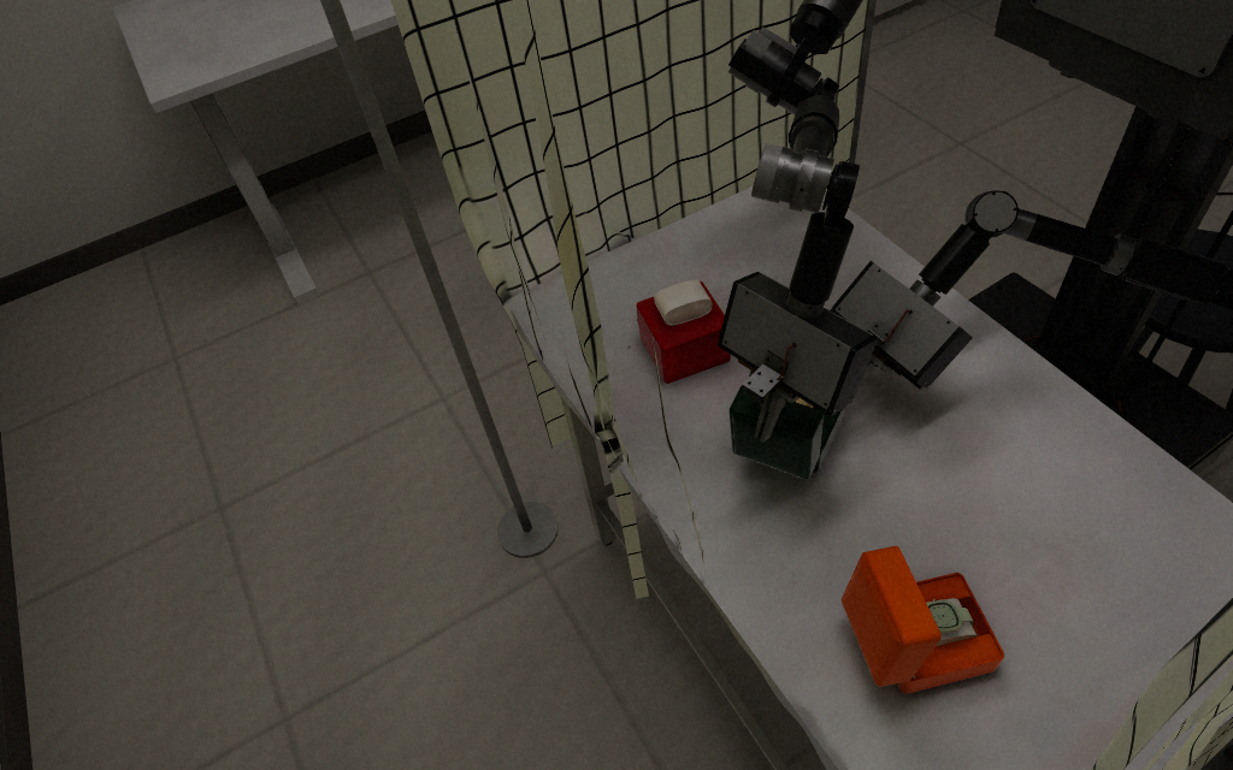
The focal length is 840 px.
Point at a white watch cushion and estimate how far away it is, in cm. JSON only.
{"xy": [677, 298], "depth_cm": 115.4}
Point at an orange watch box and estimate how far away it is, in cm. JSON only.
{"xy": [903, 653], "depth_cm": 80.0}
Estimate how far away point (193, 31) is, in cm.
211.8
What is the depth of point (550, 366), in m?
1.255
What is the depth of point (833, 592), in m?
0.982
